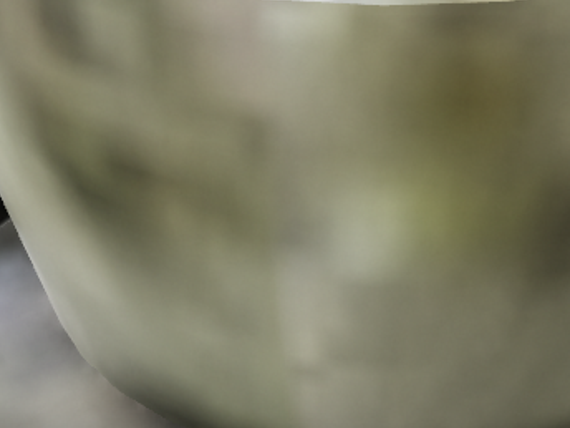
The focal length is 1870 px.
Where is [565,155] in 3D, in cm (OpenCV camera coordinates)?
(2.8, -0.6, 18.9)

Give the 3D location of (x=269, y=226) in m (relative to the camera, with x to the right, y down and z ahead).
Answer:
(-0.002, 0.001, 0.194)

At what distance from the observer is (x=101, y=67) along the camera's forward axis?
190mm

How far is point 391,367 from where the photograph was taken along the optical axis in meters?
0.211

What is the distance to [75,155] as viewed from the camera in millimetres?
200

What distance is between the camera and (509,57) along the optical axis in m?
0.180

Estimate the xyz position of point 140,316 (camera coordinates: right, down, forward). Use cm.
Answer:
(-1.7, 1.2, 21.8)

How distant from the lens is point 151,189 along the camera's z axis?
0.645ft

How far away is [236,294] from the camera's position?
205 millimetres

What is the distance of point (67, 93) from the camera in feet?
0.639

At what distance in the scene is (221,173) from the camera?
19.1 centimetres

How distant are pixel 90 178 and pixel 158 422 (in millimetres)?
44

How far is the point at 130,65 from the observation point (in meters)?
0.188
